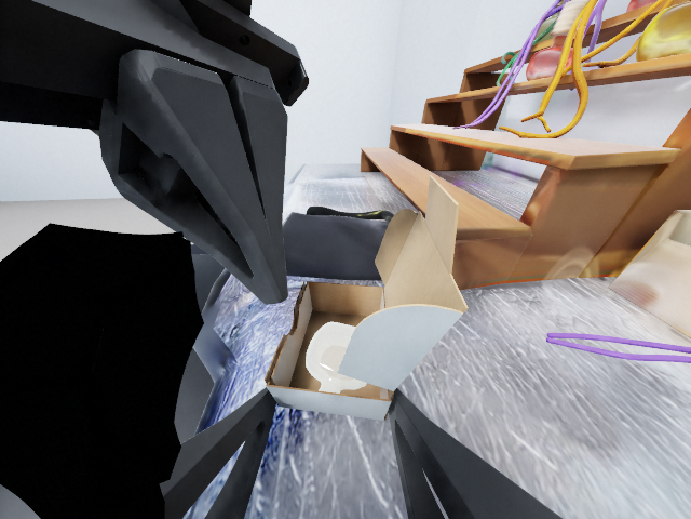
Q1. What distance is the yellow cord at <591, 54> from the camera at?
1. 0.184 m
2. 0.114 m
A1. 1. 0.184 m

Q2. What distance is the spot at <227, 51> from the camera at?
1. 0.065 m
2. 0.104 m
A2. 1. 0.065 m

Q3. What distance is the spot at <17, 104> from the camera at?
1. 0.298 m
2. 0.064 m
3. 0.644 m
4. 0.138 m
A3. 2. 0.064 m

Q4. What distance is the spot at <102, 9> from the camera at?
1. 0.042 m
2. 0.027 m
A4. 1. 0.042 m

Q5. What distance is the spot at <405, 484> from the camera at?
1. 0.148 m
2. 0.078 m
3. 0.279 m
4. 0.042 m
A5. 2. 0.078 m

Q6. What distance is the spot at <421, 283> from the camera at?
1. 0.029 m
2. 0.018 m
3. 0.080 m
4. 0.048 m
A6. 3. 0.080 m

Q7. How far is the spot at <680, 234> from me, looking through this camera?
1. 0.150 m
2. 0.066 m
3. 0.100 m
A7. 1. 0.150 m

Q8. What's the z-distance of the spot at <226, 453> from the camera?
1. 0.065 m
2. 0.044 m
3. 0.095 m
A8. 1. 0.065 m

